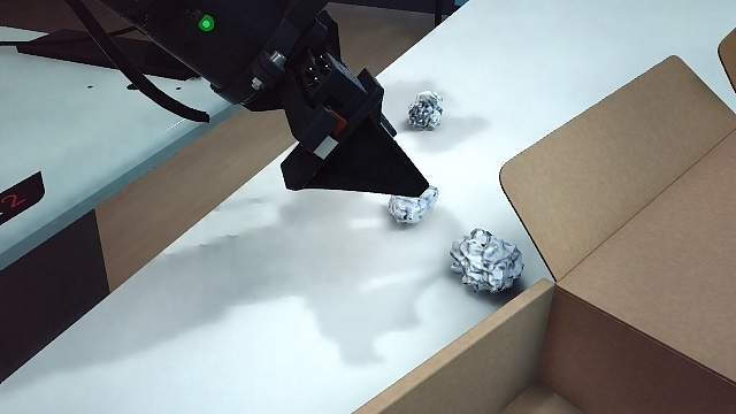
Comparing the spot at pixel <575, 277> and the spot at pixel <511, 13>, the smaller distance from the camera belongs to the spot at pixel <575, 277>.
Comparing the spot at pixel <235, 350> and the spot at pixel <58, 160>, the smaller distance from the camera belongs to the spot at pixel <235, 350>.
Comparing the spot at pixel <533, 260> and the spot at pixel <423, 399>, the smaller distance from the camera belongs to the spot at pixel <423, 399>.
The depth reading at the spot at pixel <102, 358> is 12.7 inches.
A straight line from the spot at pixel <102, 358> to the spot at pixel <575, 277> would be 9.1 inches long.
